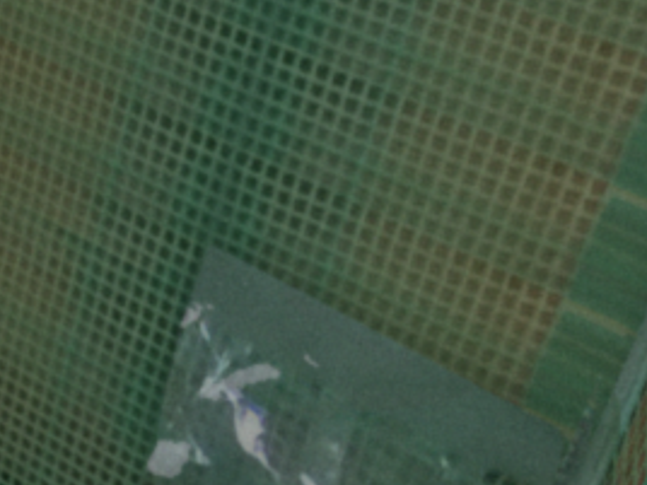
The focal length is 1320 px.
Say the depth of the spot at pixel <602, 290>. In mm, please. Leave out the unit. 430
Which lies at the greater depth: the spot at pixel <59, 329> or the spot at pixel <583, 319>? spot at pixel <59, 329>
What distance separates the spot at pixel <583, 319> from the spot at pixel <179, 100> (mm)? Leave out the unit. 170
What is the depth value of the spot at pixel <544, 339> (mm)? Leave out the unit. 442
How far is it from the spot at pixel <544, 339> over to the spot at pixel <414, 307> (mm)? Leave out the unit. 48
